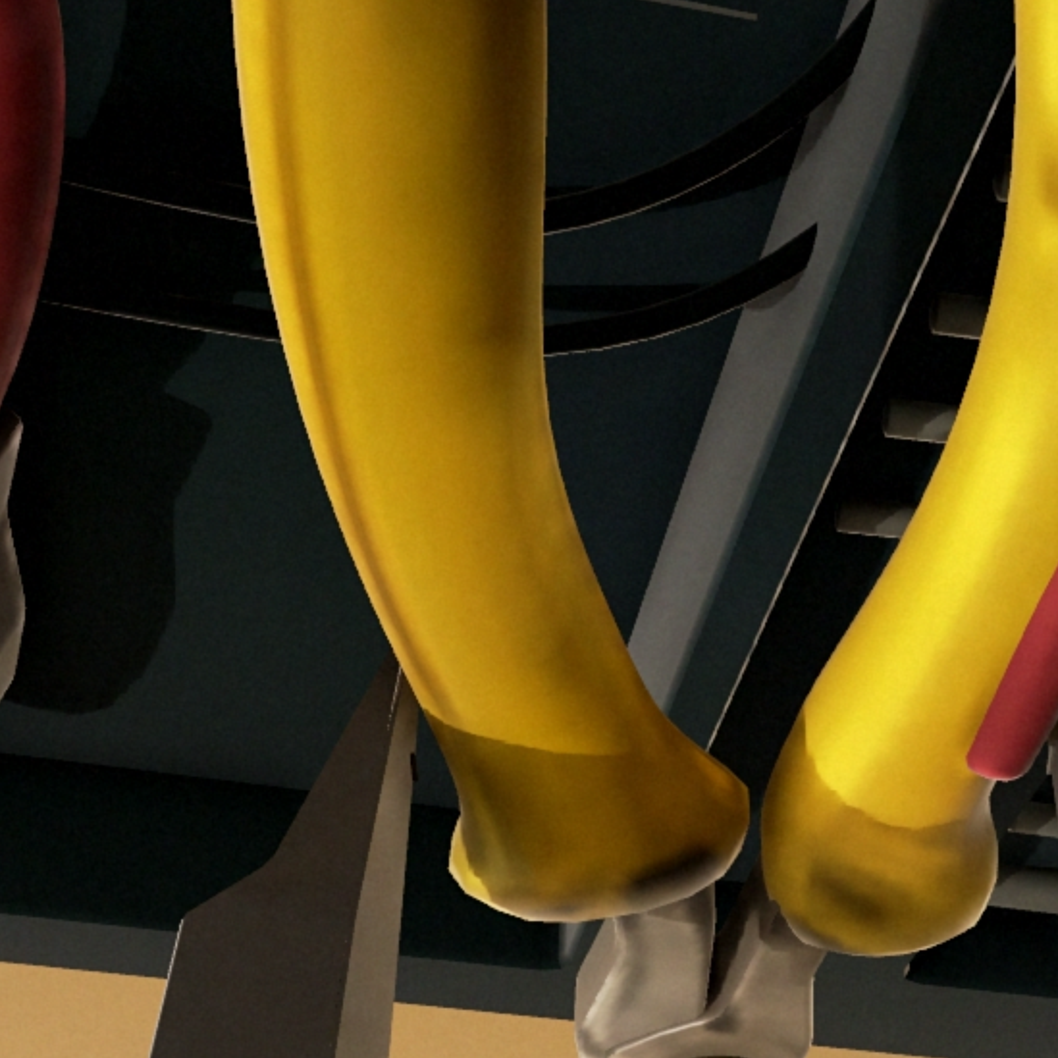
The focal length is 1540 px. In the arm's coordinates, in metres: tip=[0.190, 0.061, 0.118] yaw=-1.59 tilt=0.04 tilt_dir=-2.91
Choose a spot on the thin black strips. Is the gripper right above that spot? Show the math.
Thin black strips: pixel (845, 47)
Going straight down, the gripper lands at: (707, 294)
Error right in the image ≈ 0.014 m
Error up in the image ≈ 0.026 m
Image right, in the arm's axes = (cos(yaw), sin(yaw)) = (cos(-1.59), sin(-1.59)) = (-0.019, -1.000)
Image up, in the arm's axes = (-sin(yaw), cos(yaw)) = (1.000, -0.019)
Move = error right × image right + error up × image up = 0.014 × (-0.019, -1.000) + 0.026 × (1.000, -0.019) = (0.026, -0.014) m
New position = tip + move = (0.190, 0.061) + (0.026, -0.014) = (0.216, 0.047) m
Distance to move = √(0.026² + (-0.014)²) = 0.030 m
Lined up (within 0.02 m)? 0.030 ≥ 0.02, so no
